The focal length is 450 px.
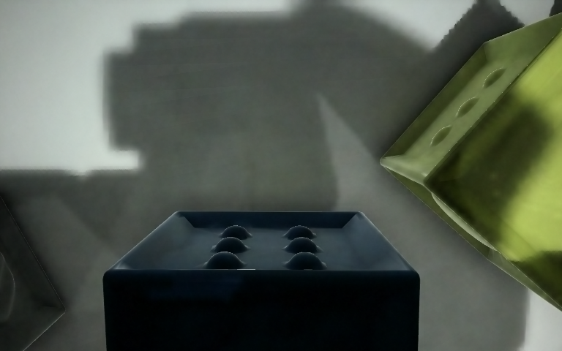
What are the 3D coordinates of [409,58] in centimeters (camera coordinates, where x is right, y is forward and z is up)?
(4.4, 15.5, 4.0)

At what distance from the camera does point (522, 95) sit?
0.104 meters

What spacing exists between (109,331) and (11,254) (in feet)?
0.331

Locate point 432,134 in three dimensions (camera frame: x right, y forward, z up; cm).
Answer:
(4.7, 14.0, 1.2)

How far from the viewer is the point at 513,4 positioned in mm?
152

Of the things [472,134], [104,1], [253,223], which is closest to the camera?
[472,134]

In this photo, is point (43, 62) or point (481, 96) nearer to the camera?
point (481, 96)

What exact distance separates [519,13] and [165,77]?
12.2cm

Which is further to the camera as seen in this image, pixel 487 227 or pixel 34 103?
pixel 34 103

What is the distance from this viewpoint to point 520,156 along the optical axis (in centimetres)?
10.7

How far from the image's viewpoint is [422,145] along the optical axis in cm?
14.1

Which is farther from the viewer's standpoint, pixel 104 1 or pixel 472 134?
pixel 104 1

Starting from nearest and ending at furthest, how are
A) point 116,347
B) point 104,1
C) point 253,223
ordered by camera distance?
point 116,347
point 253,223
point 104,1

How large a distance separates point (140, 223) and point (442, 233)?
10.8 centimetres

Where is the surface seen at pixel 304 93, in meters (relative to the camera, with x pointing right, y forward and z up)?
(0.008, 0.156, 0.028)

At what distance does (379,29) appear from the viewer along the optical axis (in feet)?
0.504

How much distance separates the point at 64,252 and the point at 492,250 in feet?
0.492

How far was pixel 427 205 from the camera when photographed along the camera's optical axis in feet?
0.519

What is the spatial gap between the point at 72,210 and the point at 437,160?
12.3 centimetres

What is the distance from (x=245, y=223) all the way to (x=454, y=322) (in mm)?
94

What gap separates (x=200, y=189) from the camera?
0.160m

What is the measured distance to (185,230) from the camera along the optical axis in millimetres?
117

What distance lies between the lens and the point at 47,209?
0.161 metres
